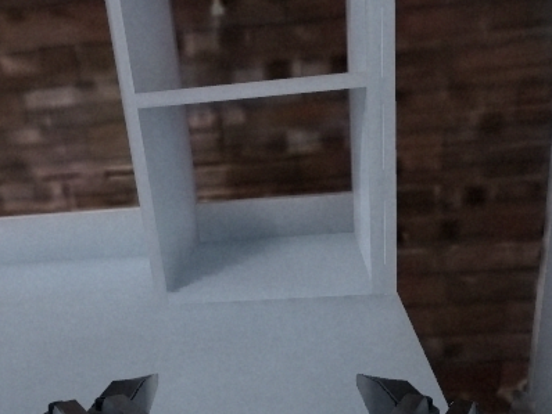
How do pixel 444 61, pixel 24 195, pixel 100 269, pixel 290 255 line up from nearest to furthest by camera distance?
pixel 290 255
pixel 100 269
pixel 444 61
pixel 24 195

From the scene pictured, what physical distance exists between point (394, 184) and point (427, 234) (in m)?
0.37

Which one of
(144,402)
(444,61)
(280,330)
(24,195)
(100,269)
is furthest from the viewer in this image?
(24,195)

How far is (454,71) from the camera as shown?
844 millimetres

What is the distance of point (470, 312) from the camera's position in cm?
93.7

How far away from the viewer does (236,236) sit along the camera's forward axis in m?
0.83

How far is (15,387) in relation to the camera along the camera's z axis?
0.46m

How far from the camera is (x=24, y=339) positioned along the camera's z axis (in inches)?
21.94

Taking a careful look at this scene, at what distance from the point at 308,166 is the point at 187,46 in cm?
28.4

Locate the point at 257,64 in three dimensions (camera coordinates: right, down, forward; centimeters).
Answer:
(-3.1, -23.4, 85.4)

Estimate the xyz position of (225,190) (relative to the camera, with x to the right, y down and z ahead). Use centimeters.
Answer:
(-9.1, -2.8, 90.6)

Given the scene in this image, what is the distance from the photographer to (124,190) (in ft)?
3.00

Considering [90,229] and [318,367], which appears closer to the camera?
[318,367]

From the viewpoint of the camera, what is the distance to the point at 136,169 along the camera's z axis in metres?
0.59

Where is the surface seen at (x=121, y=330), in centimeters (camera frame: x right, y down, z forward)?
(-17.9, 14.3, 56.3)

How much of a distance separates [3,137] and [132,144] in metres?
0.46

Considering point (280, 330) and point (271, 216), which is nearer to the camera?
point (280, 330)

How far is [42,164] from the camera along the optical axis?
91.0 centimetres

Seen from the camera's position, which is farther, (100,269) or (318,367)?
(100,269)

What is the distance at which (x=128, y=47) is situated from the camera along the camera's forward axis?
0.56m

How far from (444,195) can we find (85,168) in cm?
64.3

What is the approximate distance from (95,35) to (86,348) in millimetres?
557

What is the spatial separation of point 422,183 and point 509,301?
0.927 feet
